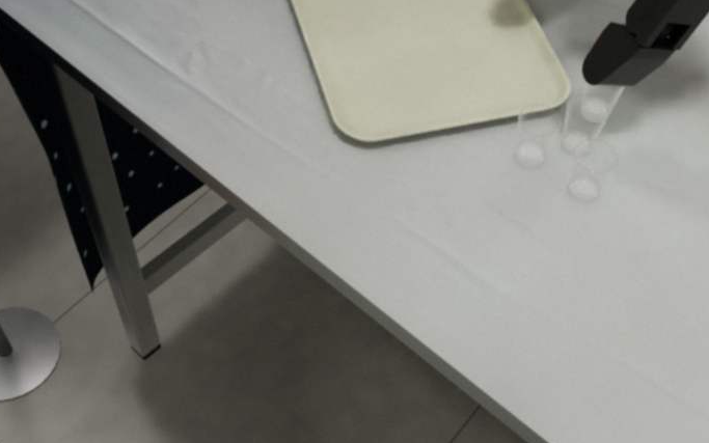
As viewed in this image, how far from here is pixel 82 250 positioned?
1238mm

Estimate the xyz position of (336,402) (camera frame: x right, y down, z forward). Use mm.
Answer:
(-27, 273, 1426)

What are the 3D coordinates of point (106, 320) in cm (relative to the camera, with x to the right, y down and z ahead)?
(-39.0, 15.5, 149.7)

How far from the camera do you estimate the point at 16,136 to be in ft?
5.621

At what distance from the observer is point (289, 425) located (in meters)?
1.401

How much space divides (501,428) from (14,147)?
980 mm

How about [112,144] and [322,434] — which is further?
[322,434]

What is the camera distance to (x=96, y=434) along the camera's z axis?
1.385m

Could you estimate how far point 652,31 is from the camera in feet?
2.124

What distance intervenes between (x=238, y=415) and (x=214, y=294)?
218 millimetres

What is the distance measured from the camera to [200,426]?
4.580 feet

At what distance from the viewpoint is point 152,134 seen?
2.508 ft

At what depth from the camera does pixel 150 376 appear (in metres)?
1.442

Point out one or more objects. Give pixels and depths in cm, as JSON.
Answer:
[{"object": "cream serving tray", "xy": [456, 8], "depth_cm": 85.1}, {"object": "clear shot glass", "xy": [542, 134], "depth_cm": 74.4}]

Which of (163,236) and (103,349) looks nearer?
(103,349)

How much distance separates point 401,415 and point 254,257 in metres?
0.367

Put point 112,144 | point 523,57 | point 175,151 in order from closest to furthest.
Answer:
point 175,151, point 523,57, point 112,144

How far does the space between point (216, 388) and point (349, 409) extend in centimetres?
20.4
